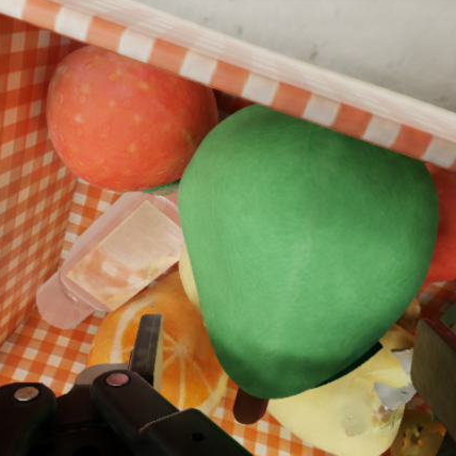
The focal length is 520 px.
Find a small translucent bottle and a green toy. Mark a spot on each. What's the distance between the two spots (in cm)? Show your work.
Small translucent bottle: pixel (140, 233), depth ~ 19.0 cm
Green toy: pixel (289, 222), depth ~ 10.7 cm
Gap across the image ~ 3.6 cm
Depth gap = 19.0 - 10.7 = 8.3 cm
Total distance = sqrt(gap across the image**2 + depth gap**2) = sqrt(3.6**2 + 8.3**2) = 9.0 cm
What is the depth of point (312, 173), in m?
0.103
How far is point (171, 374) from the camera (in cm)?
18.3
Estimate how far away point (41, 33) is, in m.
0.146
